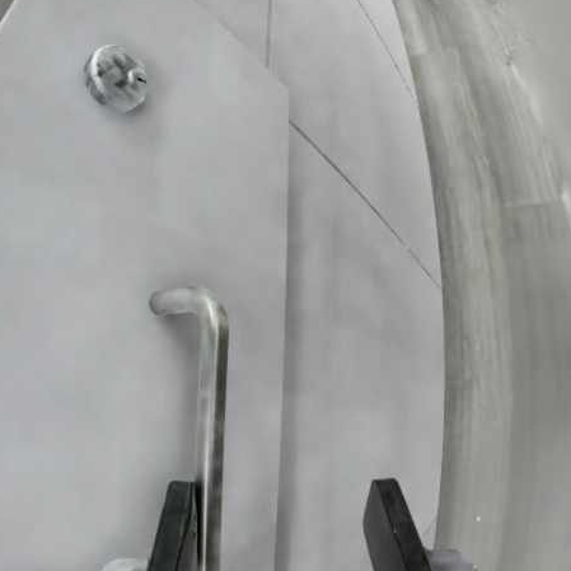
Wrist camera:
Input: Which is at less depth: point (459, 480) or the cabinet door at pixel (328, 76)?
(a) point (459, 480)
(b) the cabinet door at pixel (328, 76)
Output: (b) the cabinet door at pixel (328, 76)
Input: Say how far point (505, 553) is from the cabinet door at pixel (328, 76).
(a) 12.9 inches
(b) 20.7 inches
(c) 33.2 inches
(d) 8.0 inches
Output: (c) 33.2 inches
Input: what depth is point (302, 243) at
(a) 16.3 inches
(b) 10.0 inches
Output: (b) 10.0 inches
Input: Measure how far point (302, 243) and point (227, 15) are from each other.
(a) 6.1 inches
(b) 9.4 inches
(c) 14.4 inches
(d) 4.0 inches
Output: (a) 6.1 inches
